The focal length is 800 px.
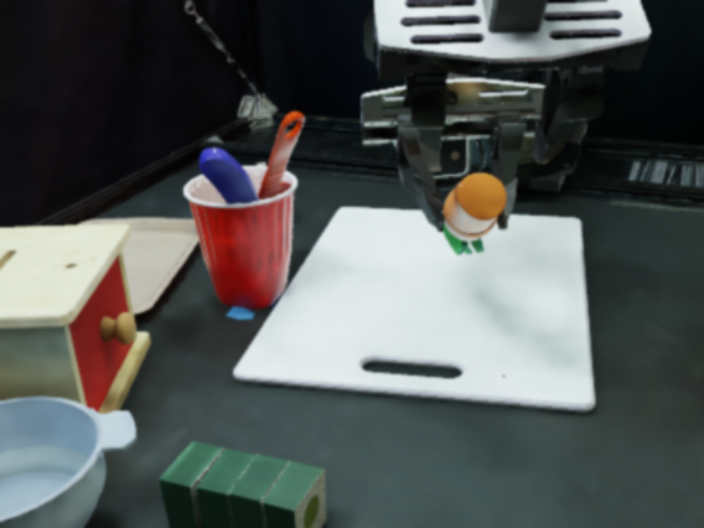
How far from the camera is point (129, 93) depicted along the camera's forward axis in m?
1.034

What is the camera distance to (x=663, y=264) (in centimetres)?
78.5

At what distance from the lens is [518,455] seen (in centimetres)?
53.5

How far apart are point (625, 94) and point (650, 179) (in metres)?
0.175

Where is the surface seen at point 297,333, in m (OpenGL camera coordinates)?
(-0.046, -0.059, -0.682)

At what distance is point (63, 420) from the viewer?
0.529 m

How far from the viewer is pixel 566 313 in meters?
0.692

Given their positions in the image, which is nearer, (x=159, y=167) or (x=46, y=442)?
(x=46, y=442)

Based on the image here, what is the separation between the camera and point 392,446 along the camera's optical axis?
1.807 ft

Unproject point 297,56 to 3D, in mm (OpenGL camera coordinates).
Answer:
(-85, 323, -1252)

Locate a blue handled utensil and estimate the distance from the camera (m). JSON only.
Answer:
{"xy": [232, 188], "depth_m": 0.661}

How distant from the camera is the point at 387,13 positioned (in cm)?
43.8

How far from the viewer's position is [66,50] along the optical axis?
92.3cm

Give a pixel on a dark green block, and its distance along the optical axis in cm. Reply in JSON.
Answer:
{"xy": [304, 496], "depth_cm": 45.3}

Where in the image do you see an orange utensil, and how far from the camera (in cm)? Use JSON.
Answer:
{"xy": [283, 154], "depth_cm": 67.0}

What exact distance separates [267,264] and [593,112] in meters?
0.343

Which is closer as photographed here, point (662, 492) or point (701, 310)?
point (662, 492)

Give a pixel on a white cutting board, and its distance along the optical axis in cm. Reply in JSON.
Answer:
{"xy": [536, 263], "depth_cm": 78.5}

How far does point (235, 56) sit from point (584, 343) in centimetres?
81.1

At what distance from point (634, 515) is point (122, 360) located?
1.295 feet

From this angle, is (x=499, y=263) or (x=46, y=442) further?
(x=499, y=263)

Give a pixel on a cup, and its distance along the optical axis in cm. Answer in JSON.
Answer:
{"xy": [228, 241], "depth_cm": 69.4}
